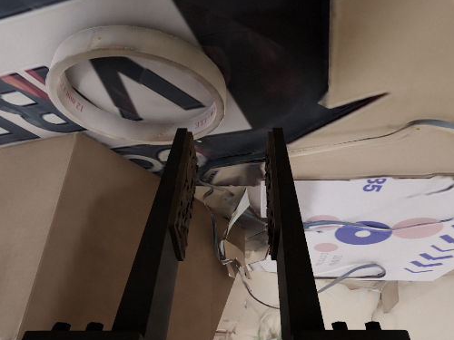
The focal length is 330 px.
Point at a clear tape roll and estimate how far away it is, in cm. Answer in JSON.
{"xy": [101, 122], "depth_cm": 18.5}
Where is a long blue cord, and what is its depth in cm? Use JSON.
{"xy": [314, 225], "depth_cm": 31.9}
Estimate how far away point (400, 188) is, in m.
0.269
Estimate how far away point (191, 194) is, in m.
0.134
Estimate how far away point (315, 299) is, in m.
0.087
